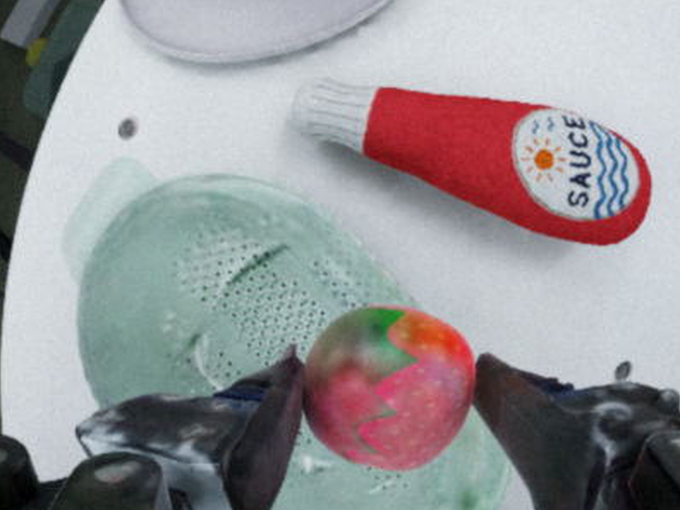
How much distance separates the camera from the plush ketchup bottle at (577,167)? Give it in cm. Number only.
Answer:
16.8
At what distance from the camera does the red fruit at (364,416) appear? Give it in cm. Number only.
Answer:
8.1
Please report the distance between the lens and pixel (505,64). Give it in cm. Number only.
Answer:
23.7
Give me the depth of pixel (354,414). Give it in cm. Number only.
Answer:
8.1
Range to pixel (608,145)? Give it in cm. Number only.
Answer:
16.6
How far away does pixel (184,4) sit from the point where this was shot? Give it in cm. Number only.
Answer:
24.6
